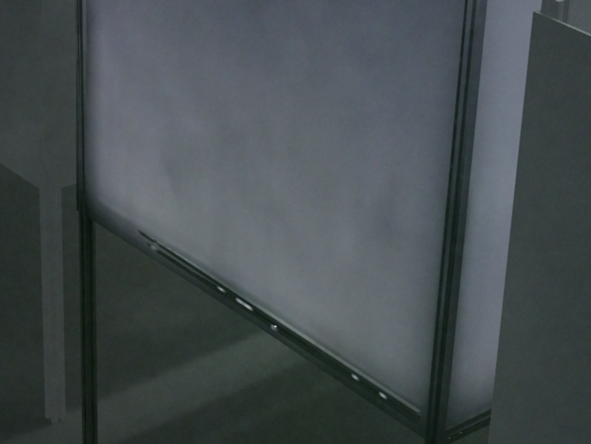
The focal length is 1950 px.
### Please report the distance between the lens and point x=256, y=293. I need it in metres.
4.27 m.

### Please report the distance between the lens and point x=480, y=25. I need it in metres.
3.48 m.

### Please report the distance between the lens and point x=287, y=61. I need it in metres.
3.94 m.

### Please report the distance between the lens and point x=373, y=66. I need it in metres.
3.74 m.

### Please report the distance between the lens and point x=428, y=359. I need it in metres.
3.86 m.

### Please report the distance between the lens and point x=438, y=69. I need it in metres.
3.60 m.

